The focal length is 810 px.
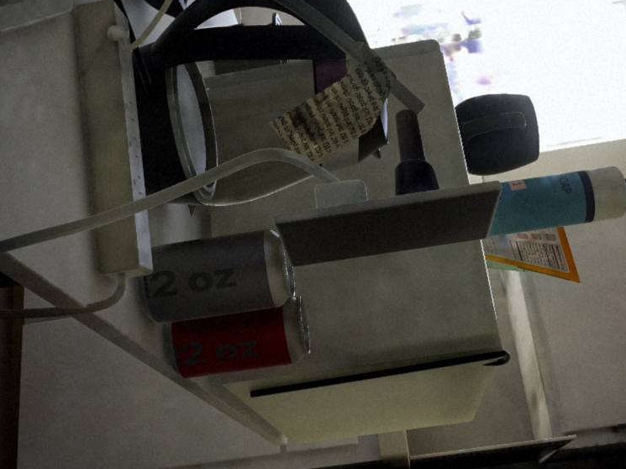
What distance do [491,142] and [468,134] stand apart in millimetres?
32

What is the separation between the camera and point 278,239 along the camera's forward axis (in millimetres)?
662

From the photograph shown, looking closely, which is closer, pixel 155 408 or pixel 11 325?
pixel 155 408

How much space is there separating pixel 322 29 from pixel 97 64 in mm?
205

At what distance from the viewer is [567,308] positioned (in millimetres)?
2055

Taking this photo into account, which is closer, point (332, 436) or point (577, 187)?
point (577, 187)

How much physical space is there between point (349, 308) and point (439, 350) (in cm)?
10.3

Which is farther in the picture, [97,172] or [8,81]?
[97,172]

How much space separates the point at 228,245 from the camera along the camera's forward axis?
0.654m

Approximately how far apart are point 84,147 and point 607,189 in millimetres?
587

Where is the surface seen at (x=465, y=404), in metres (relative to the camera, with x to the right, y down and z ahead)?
(0.215, 0.241, 1.142)

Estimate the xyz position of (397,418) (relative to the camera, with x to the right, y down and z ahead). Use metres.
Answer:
(0.124, 0.270, 1.188)

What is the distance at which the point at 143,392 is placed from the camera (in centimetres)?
188.4

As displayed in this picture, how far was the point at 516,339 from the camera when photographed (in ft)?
7.595

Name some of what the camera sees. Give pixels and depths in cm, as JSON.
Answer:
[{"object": "can", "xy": [252, 271], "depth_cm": 64.2}, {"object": "white power strip", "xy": [95, 18], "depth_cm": 59.6}]

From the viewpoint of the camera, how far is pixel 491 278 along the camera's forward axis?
2421 millimetres

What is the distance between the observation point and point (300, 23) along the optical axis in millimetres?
2226

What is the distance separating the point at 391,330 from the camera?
2.743 feet
